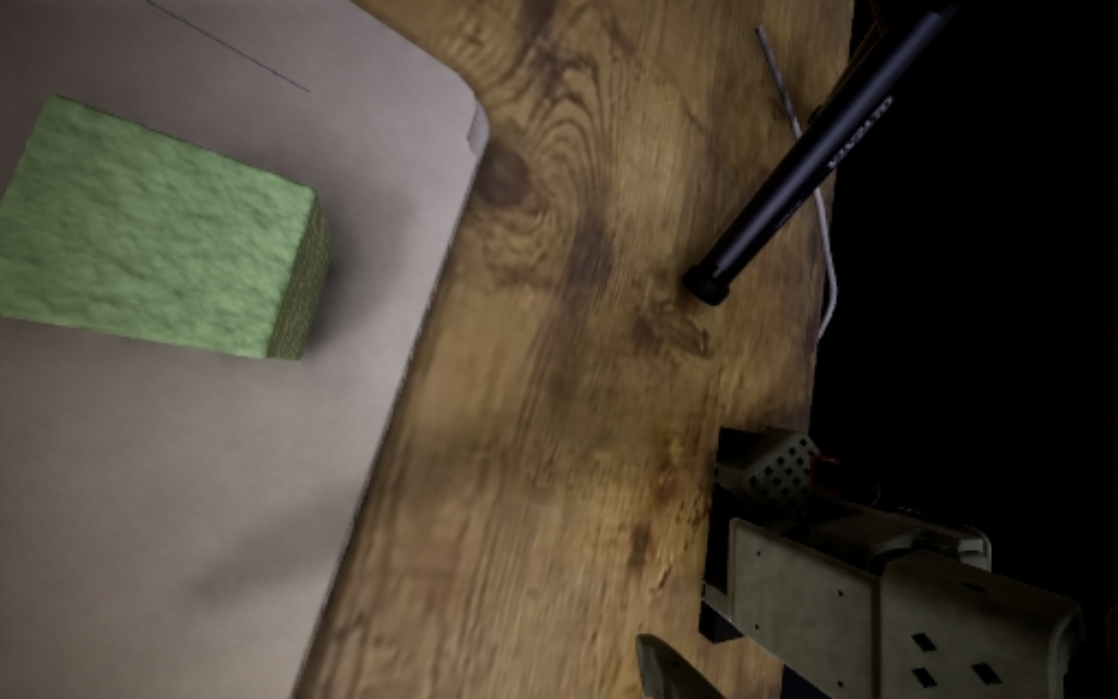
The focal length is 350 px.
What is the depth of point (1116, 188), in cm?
63.3
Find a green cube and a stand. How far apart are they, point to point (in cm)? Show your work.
Green cube: pixel (217, 278), depth ≈ 5.8 cm
Stand: pixel (861, 97), depth ≈ 12.2 cm
Offset in the image plane ≈ 18.2 cm
Depth offset = 12.2 - 5.8 = 6.4 cm
Straight-line distance = √(offset in the image plane² + depth offset²) = √(18.2² + 6.4²) = 19.3 cm
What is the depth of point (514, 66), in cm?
13.6
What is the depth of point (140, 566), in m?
0.07
